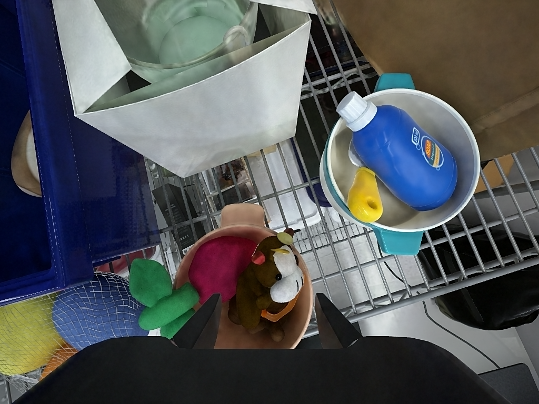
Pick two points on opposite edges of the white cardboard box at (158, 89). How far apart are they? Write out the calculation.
Real size ~ 14.6 cm
Edges: (69, 89), (301, 89)
Apparent size = 301 - 69 = 232 px
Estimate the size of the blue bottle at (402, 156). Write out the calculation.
Real size ~ 12.4 cm
Edges: (341, 100), (449, 198)
Apparent size = sqrt((449 - 341)**2 + (198 - 100)**2) = 146 px
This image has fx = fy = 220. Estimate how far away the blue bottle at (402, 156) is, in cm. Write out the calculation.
Distance from the camera = focal length * real size / apparent size = 220 * 12.4 / 146 = 18.7 cm
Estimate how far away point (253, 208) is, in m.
0.198
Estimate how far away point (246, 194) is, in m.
0.597
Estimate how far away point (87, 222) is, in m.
0.151
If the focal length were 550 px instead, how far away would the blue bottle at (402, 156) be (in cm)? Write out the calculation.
Distance from the camera = focal length * real size / apparent size = 550 * 12.4 / 146 = 46.7 cm
